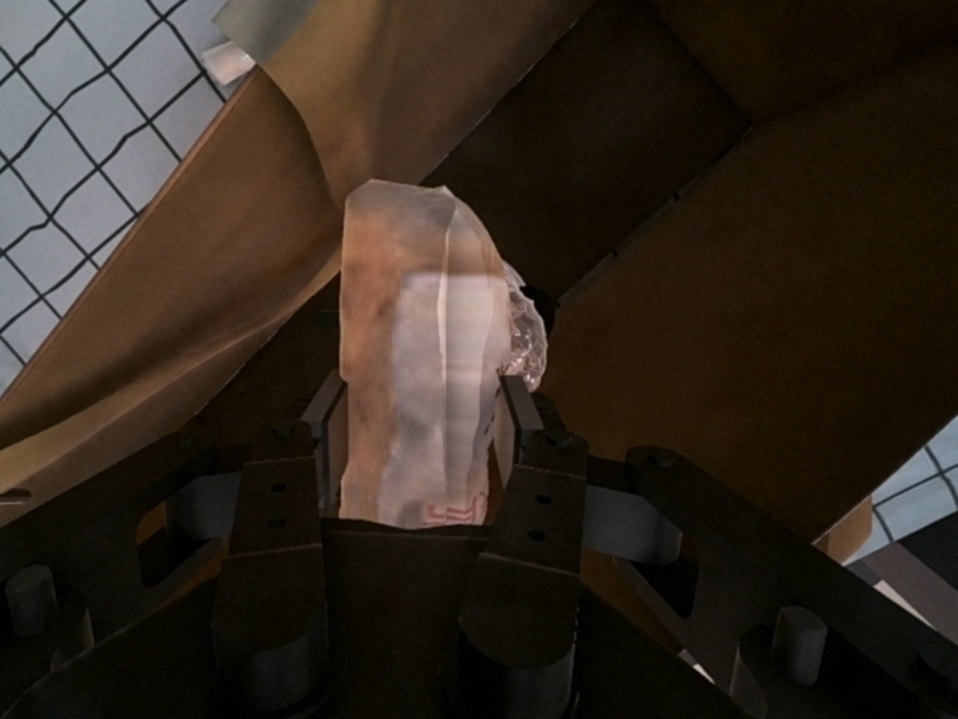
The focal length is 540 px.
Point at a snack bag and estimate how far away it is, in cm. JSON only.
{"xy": [408, 442], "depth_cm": 13.1}
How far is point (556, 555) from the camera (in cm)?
7.1
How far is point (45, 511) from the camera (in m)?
0.09
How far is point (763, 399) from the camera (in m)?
0.13
